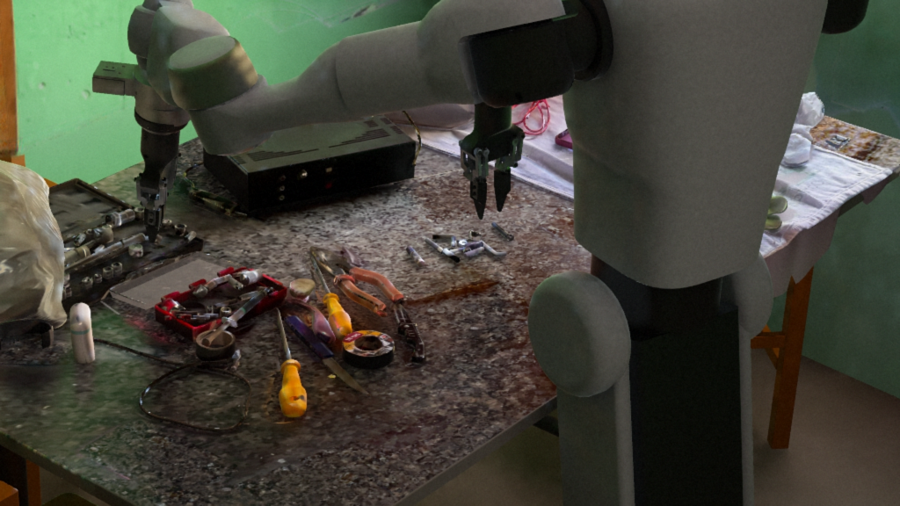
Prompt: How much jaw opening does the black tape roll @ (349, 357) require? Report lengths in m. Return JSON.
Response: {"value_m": 0.06}

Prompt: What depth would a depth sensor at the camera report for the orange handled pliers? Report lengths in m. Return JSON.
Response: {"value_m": 2.83}

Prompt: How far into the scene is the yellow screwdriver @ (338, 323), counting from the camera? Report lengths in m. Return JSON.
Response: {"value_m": 2.67}

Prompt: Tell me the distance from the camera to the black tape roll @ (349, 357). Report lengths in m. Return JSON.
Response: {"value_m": 2.62}

